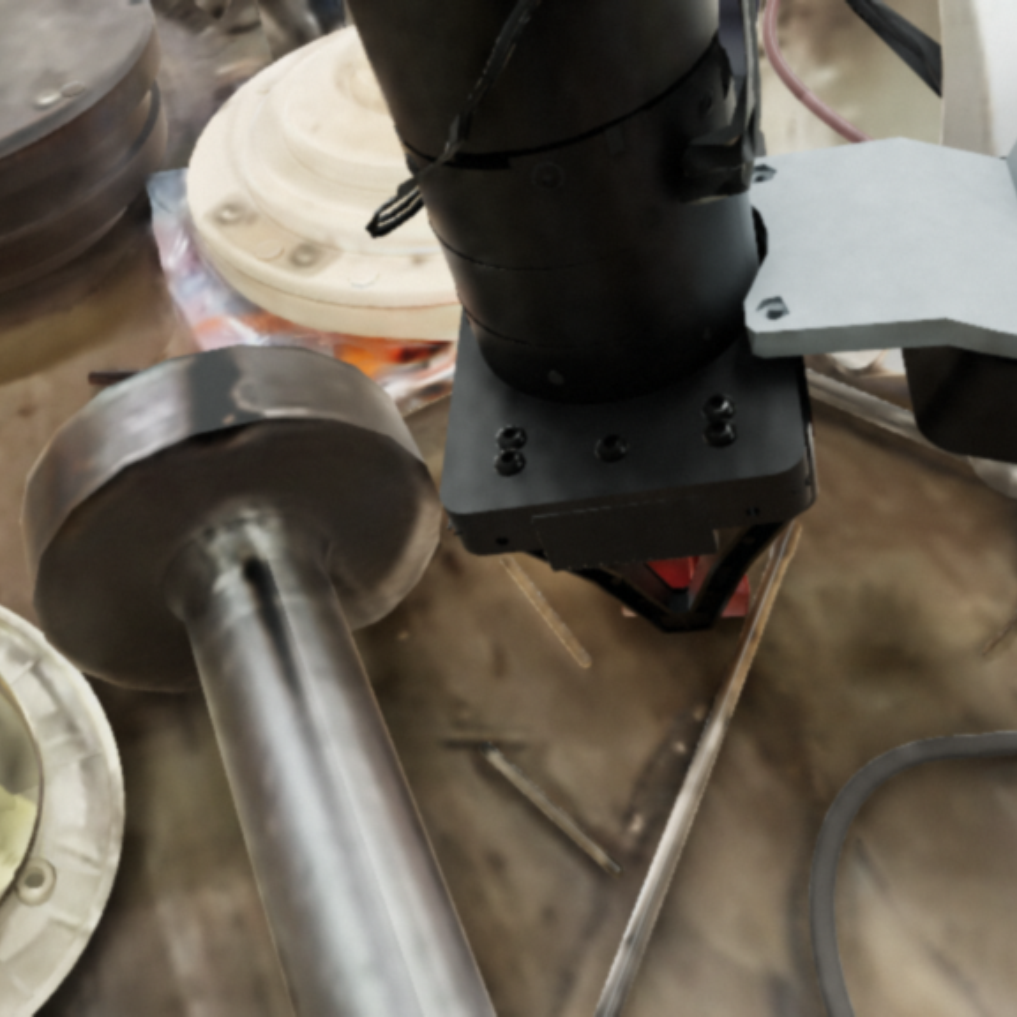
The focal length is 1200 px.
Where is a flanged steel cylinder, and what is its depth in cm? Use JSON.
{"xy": [140, 583], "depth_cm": 27.8}
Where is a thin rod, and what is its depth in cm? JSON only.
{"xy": [710, 742], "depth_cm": 28.0}
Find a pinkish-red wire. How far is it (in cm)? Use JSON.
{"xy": [793, 82], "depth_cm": 27.7}
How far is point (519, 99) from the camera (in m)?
0.178
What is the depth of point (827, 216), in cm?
22.4
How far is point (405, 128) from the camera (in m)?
0.197
